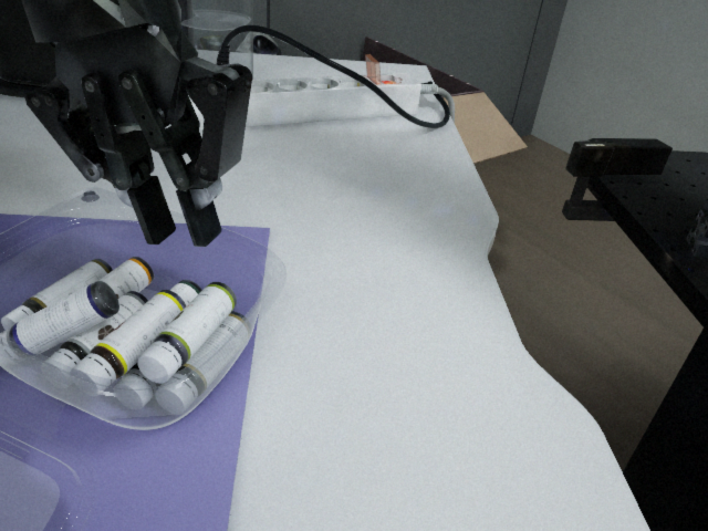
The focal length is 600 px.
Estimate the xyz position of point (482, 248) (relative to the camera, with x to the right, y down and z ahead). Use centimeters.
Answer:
(11.8, -1.6, 55.4)

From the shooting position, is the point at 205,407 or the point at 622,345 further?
the point at 622,345

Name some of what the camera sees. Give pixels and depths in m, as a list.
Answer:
- black power cable (323,58): 0.645 m
- white bottle (178,336): 0.355 m

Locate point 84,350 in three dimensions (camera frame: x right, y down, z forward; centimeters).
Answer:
(-16.6, 5.2, 37.2)

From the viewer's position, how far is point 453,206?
613mm

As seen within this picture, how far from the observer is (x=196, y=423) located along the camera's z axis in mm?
362

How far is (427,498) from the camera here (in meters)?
0.338

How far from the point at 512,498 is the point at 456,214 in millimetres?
317

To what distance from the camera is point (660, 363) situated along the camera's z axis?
1564mm

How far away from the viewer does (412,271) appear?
514mm

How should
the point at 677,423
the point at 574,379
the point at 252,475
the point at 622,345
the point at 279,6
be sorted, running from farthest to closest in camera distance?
the point at 279,6
the point at 622,345
the point at 574,379
the point at 677,423
the point at 252,475

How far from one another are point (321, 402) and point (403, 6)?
1858 mm

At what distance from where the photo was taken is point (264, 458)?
0.350m

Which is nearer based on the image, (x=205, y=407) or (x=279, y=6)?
(x=205, y=407)

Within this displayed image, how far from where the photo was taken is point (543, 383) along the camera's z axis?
0.419 m

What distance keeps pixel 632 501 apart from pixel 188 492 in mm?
251

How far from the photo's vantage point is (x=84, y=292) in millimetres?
366

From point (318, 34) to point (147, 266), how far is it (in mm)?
1581
